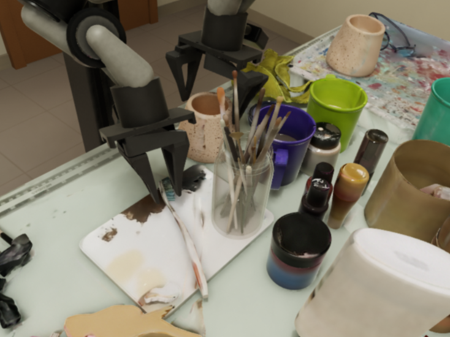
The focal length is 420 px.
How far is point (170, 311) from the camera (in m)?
0.45
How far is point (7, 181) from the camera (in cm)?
162.7
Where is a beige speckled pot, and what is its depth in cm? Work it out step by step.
Location: (351, 54)
Edges: (346, 75), (365, 15)
Span in pixels = √((365 - 346)² + (75 - 15)²) = 63 px
Real span ≈ 12.4 cm
Distance = focal length · real span / span in pixels = 420 · 12.4 / 63 = 82.7 cm
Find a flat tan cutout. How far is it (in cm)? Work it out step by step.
Location: (110, 331)
Edges: (63, 328), (178, 328)
Span in pixels = 178 - 63 = 115 px
Real span ≈ 11.4 cm
Distance = focal length · real span / span in pixels = 420 · 11.4 / 115 = 41.6 cm
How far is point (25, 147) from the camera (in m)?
1.77
